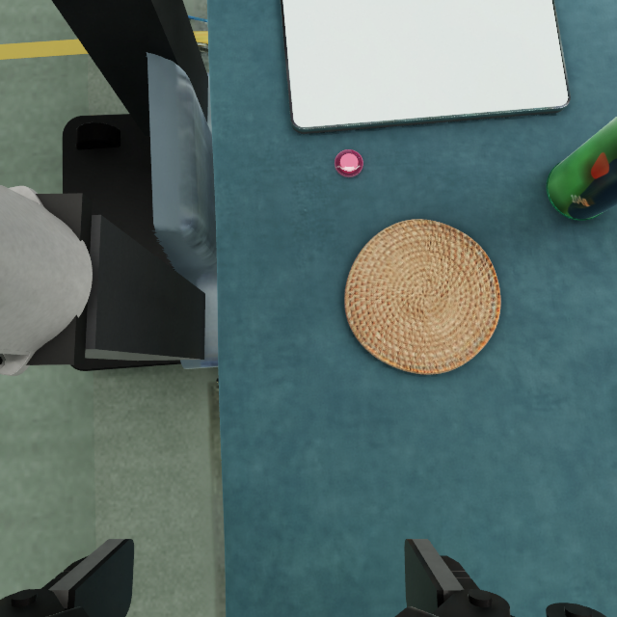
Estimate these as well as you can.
How far are the fingers' ends from the brown woven round coaster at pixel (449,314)? Tell me briefly.

Roughly 13.8 inches.

Does the spot at pixel (400,573) lie closer than 9 inches to the tips of the claw?

no

In 3D, how far are the fingertips from the spot at pixel (337,277)? Tell me briefly.

Approximately 13.4 inches.

